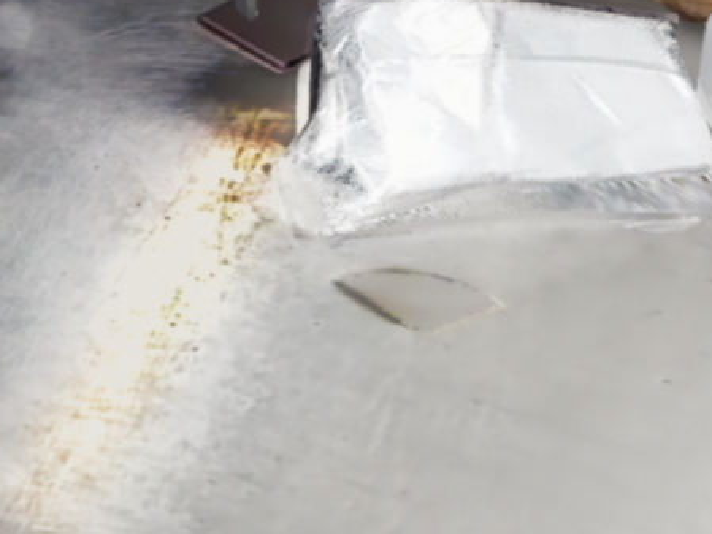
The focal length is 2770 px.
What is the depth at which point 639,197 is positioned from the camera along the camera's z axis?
1500 mm

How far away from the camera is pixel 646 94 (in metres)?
1.543

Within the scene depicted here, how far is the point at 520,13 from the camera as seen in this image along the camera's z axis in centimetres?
160.1

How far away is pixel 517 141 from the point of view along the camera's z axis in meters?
1.508

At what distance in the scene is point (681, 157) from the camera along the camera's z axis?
1.502m

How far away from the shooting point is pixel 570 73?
1.552 m

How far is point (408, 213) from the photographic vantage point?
1.482 metres
